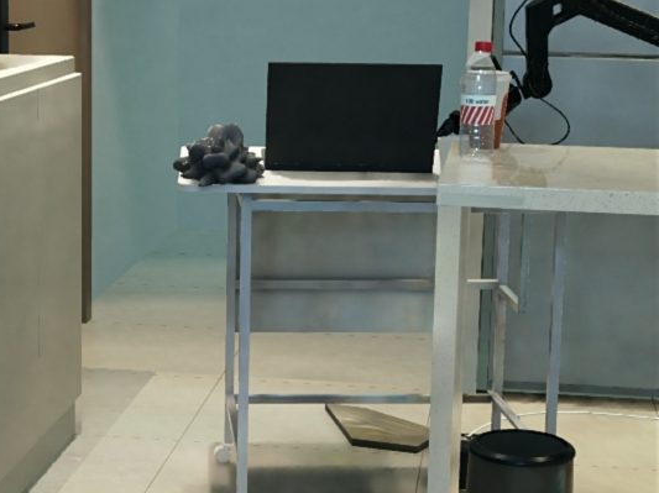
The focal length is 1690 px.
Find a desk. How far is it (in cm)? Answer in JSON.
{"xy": [328, 273], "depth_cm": 400.7}
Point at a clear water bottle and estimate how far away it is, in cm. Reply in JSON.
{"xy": [480, 95], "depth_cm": 308.4}
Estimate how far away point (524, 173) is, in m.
2.95
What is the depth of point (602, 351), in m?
4.60
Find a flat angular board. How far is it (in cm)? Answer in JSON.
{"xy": [360, 434], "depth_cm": 422.9}
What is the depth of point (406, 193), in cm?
341.3
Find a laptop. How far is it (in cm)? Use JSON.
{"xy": [301, 121], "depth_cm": 354.0}
